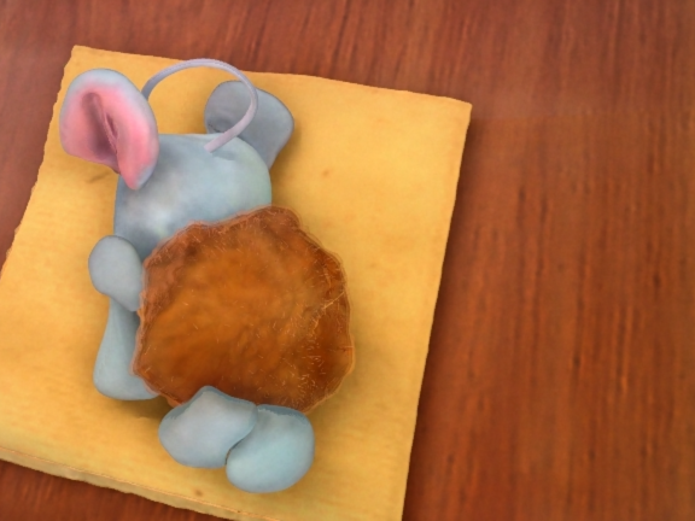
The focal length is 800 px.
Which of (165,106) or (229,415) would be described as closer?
(229,415)

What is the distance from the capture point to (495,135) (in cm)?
19.8

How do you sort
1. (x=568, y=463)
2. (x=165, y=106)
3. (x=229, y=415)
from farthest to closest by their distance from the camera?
(x=165, y=106), (x=568, y=463), (x=229, y=415)

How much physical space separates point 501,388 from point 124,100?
0.101 metres

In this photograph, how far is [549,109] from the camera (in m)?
0.200

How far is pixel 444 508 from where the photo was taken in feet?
0.568

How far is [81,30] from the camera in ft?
0.705

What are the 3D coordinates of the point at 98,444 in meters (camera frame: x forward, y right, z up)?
(0.175, -0.055, -0.041)

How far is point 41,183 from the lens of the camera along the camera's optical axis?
19.6 cm

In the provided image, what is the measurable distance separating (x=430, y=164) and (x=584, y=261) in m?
0.042

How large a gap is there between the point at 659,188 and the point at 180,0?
13.2cm

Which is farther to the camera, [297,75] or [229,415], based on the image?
[297,75]

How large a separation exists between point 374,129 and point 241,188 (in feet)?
0.141

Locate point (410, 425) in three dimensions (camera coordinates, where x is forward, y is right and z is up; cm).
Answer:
(17.4, 1.4, -3.5)

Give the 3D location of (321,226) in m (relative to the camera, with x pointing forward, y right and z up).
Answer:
(0.188, -0.006, 0.008)

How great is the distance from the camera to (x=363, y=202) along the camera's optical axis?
0.621 feet

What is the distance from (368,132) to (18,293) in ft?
0.303

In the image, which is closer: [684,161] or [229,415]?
[229,415]

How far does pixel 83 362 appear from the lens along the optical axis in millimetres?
181

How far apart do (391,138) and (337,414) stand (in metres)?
0.067

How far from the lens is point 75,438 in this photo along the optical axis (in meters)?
0.175

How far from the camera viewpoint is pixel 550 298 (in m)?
0.186

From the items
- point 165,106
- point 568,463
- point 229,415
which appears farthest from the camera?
point 165,106
